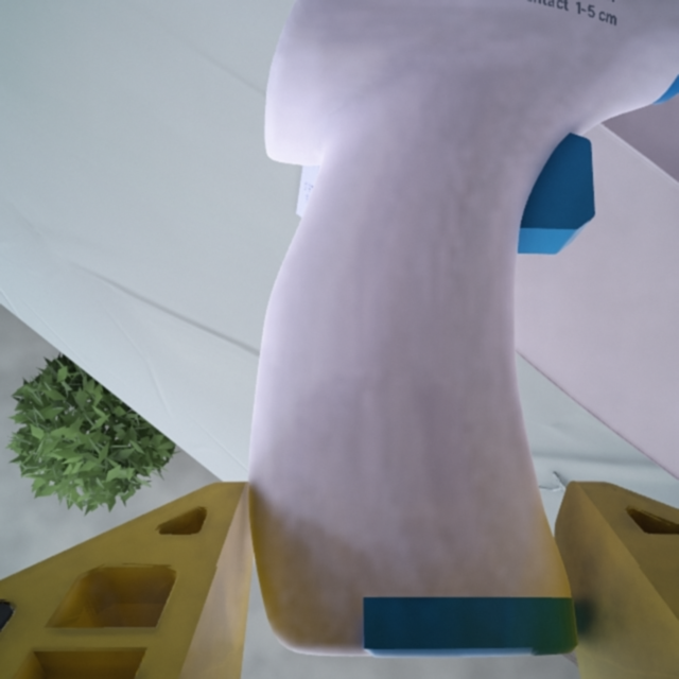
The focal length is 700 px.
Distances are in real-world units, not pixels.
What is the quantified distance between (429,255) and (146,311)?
1.068 meters

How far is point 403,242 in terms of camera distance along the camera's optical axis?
10.3cm

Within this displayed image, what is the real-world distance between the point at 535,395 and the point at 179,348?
0.683 metres

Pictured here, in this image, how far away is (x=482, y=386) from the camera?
97mm

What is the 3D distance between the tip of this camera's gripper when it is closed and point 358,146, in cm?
5.7

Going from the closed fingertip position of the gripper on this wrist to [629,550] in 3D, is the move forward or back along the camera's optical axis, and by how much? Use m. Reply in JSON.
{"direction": "back", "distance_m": 0.022}

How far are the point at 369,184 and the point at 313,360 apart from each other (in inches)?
1.20

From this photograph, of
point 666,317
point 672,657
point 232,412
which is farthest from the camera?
point 232,412

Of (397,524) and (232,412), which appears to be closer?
(397,524)

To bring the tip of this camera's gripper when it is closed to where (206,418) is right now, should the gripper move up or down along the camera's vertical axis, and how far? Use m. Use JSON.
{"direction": "down", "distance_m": 0.129}

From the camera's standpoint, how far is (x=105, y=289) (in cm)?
116.8

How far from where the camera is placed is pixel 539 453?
0.699 m

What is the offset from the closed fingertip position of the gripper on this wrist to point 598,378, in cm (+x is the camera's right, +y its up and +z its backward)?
(7.5, 1.2, -12.6)

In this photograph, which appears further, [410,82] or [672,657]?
[410,82]

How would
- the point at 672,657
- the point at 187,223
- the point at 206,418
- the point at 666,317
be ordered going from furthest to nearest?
the point at 206,418 → the point at 187,223 → the point at 666,317 → the point at 672,657

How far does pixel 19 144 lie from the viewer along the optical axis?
953 mm

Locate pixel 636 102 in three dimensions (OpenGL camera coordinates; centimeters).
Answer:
(5.9, 4.7, -13.9)

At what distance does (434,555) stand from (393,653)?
12 mm

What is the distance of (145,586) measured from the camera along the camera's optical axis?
8.1cm

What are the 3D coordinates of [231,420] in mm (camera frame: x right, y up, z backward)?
(-195, -147, -1261)

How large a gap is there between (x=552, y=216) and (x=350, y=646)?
0.077 meters

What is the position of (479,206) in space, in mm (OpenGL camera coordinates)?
(22, 21, -108)

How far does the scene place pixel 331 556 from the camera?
0.286 feet

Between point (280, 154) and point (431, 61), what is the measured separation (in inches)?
1.31

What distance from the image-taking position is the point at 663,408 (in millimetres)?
227

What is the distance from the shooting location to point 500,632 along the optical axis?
0.085m

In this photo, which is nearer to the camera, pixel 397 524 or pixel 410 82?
pixel 397 524
